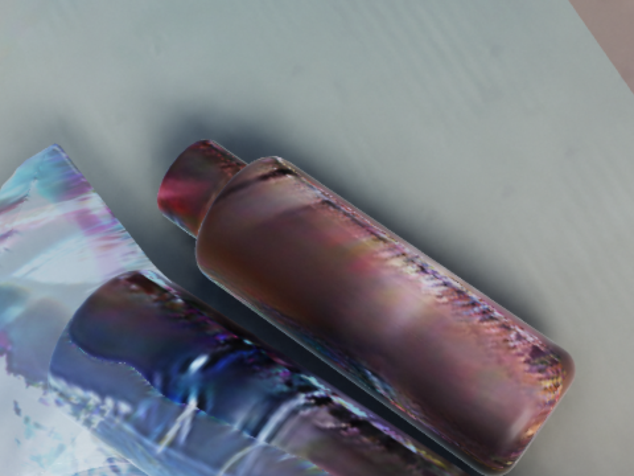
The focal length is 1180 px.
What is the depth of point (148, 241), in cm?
52.9
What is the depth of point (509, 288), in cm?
49.9
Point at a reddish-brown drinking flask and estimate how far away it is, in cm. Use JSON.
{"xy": [363, 319], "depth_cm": 44.8}
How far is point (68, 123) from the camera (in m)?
0.542
